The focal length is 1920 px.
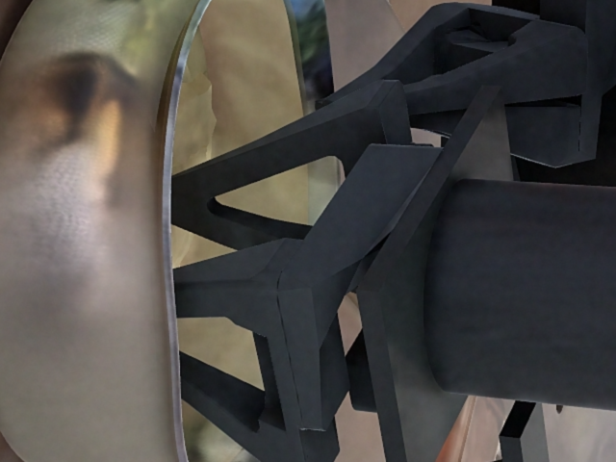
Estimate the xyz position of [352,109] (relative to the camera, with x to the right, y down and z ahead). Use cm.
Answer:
(1.2, -3.4, 53.5)

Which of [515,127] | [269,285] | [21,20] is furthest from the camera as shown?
[515,127]

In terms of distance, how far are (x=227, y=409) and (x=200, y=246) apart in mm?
131

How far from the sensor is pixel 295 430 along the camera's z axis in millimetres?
492

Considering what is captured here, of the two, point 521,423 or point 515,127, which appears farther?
point 515,127

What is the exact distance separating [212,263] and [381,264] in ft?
0.169

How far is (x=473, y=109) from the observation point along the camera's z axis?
526 mm

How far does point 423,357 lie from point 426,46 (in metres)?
0.162

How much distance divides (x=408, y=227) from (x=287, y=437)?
63 mm

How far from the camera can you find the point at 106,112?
48.4 cm

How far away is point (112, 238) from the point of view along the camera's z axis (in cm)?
48.2

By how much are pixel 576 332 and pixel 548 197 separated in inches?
1.47

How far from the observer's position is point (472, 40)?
0.626m

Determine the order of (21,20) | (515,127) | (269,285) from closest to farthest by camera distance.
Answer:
(269,285)
(21,20)
(515,127)

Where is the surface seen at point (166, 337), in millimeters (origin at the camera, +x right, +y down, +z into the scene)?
(-35, 27, 483)

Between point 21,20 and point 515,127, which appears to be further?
point 515,127

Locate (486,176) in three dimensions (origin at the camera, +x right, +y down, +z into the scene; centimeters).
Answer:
(4.9, -1.5, 52.7)

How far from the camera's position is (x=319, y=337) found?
0.473m

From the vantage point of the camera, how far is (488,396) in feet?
1.646

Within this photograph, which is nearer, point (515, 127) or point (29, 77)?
point (29, 77)

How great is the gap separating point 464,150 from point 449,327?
0.051 metres

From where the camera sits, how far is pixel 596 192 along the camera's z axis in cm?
48.9

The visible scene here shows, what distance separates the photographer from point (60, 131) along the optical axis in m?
0.484
